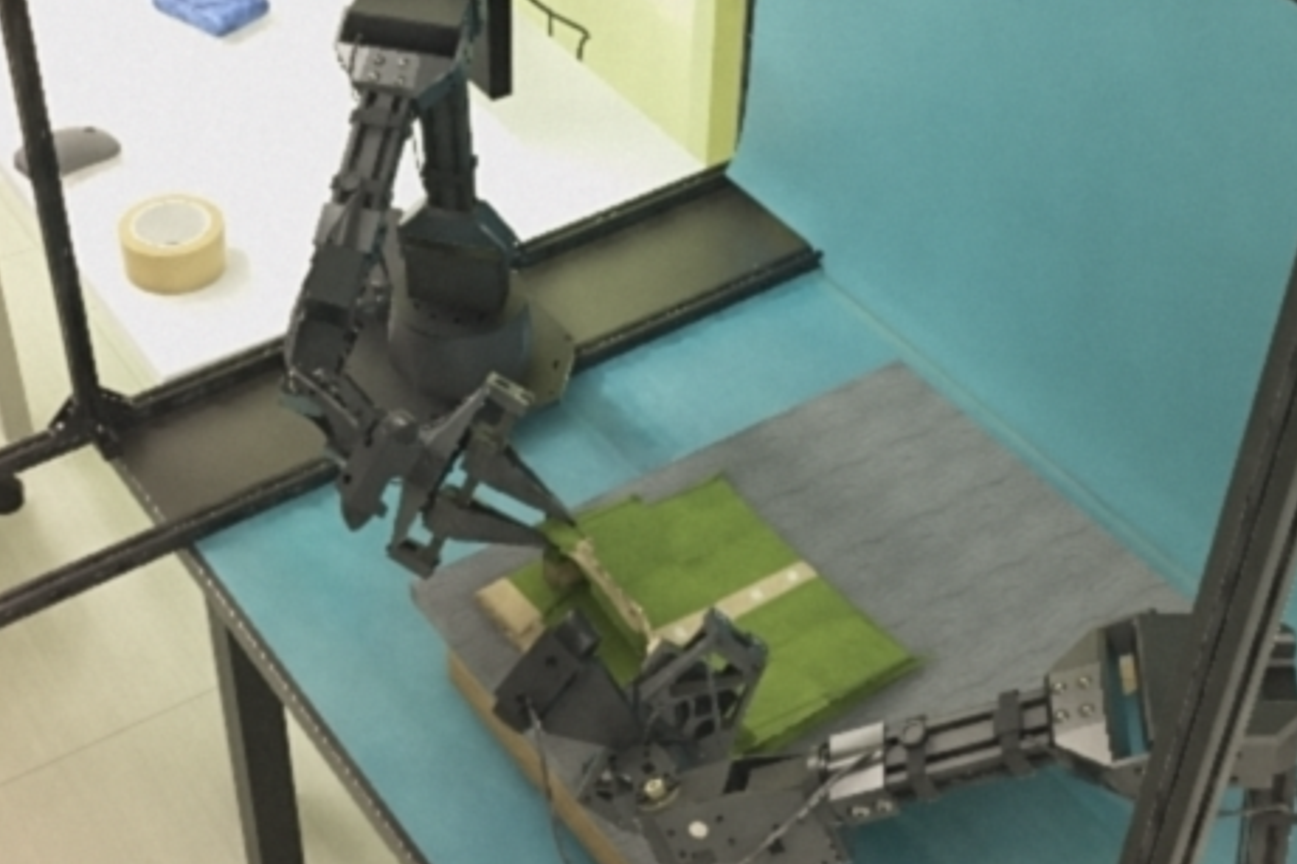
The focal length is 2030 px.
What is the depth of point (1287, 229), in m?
1.570
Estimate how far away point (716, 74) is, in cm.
263.1
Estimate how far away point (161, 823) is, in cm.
240.8
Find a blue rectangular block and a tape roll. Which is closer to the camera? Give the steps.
Blue rectangular block: at (215, 9), depth ≈ 237.0 cm
Tape roll: at (144, 271), depth ≈ 199.3 cm
Compare the depths: 199.3 < 237.0
Closer: tape roll
